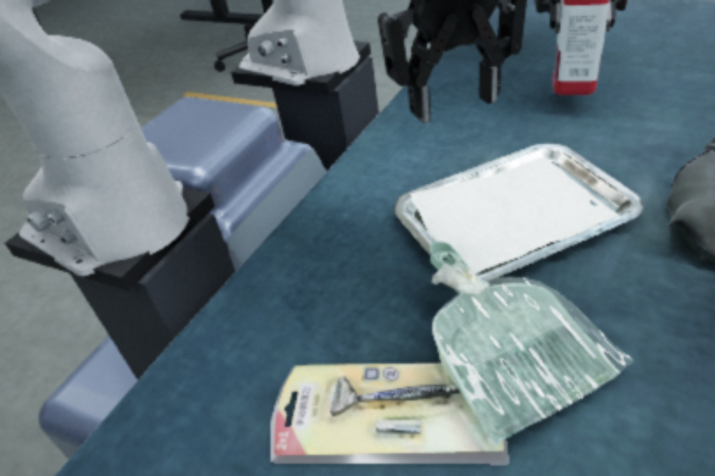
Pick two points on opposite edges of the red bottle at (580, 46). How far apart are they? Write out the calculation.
Real span: about 6.1 cm
Endpoints: (557, 44), (602, 49)
Apparent span = sqrt((602 - 557)^2 + (49 - 44)^2) = 45 px
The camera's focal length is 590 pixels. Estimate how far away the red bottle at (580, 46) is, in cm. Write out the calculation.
Depth = focal length * real span / apparent span = 590 * 6.1 / 45 = 80.0 cm
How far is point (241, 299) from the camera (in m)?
0.66
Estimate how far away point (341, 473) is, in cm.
49.5
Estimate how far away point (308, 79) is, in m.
1.02
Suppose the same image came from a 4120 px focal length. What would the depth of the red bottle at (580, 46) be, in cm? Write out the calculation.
Depth = focal length * real span / apparent span = 4120 * 6.1 / 45 = 558.5 cm
